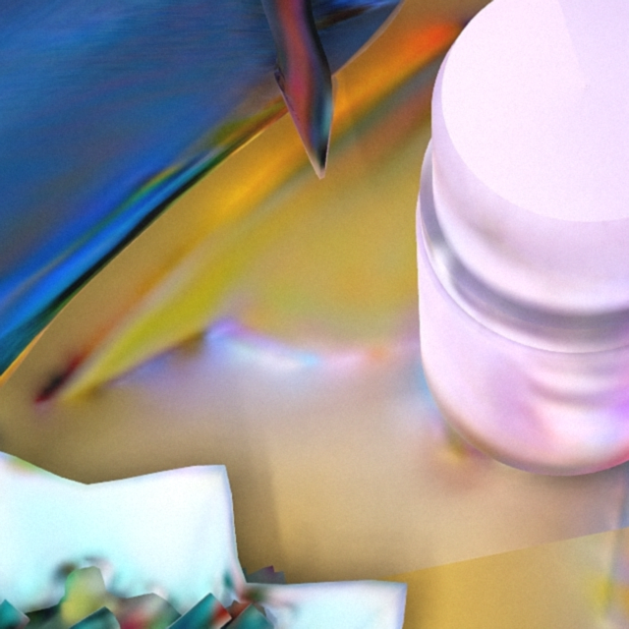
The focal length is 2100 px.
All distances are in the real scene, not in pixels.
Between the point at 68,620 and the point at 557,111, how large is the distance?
0.550ft

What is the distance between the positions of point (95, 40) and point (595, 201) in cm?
13.4

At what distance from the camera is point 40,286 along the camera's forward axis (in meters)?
0.48

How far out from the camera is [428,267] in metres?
0.43

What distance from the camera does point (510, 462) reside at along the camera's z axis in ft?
1.59

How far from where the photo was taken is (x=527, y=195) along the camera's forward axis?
0.38m

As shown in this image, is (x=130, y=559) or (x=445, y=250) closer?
(x=445, y=250)

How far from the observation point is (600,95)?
0.39m

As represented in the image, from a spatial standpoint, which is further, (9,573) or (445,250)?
(9,573)

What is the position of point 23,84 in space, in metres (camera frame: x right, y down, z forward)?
(-0.063, -0.050, 0.458)

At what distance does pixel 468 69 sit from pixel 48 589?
0.536ft

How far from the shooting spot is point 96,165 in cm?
47.9

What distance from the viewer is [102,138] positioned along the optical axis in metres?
0.48

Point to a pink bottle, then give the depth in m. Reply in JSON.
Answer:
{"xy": [520, 418], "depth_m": 0.458}

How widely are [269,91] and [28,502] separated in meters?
0.11

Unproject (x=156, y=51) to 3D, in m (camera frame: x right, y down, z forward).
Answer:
(-0.035, -0.059, 0.472)

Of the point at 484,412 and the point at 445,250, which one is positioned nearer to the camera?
the point at 445,250

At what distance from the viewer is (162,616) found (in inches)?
18.62
